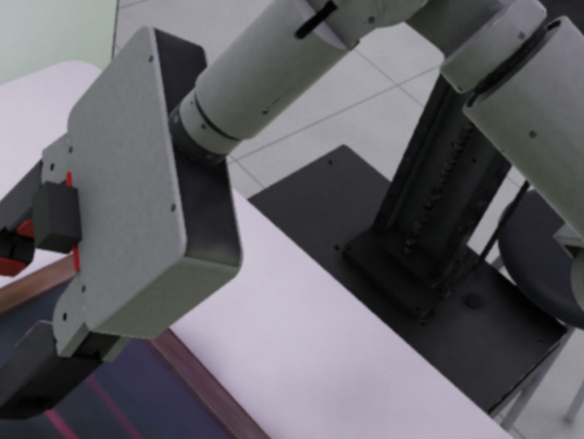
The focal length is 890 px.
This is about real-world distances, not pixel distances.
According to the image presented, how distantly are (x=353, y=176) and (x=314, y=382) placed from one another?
2.483ft

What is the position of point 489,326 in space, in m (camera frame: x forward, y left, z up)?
(1.401, -0.315, -0.170)

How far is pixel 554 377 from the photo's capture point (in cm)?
189.8

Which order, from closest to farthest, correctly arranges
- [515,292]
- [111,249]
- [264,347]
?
[111,249] → [264,347] → [515,292]

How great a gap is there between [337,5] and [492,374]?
0.982m

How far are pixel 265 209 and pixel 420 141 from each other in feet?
1.025

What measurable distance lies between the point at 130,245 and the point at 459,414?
0.454m

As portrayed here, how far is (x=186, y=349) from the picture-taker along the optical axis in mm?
823

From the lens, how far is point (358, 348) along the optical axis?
0.890 m

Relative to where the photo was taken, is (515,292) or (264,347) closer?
(264,347)

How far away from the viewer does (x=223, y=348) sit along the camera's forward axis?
852mm

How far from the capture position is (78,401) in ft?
2.513

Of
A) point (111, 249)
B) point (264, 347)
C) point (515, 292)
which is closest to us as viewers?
point (111, 249)

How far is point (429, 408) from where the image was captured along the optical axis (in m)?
0.860

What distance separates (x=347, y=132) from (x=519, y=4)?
1.835 meters

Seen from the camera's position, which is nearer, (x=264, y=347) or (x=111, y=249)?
(x=111, y=249)

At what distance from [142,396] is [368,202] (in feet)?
2.667

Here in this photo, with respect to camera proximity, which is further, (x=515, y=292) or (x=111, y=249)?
(x=515, y=292)

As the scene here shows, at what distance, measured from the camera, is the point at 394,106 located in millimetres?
2409

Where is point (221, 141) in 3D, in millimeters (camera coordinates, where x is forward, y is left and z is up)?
(521, 41, 45)

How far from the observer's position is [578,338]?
6.534ft

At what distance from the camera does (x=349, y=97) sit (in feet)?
7.839

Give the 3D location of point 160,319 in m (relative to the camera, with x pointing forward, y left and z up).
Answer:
(0.556, 0.083, -0.063)
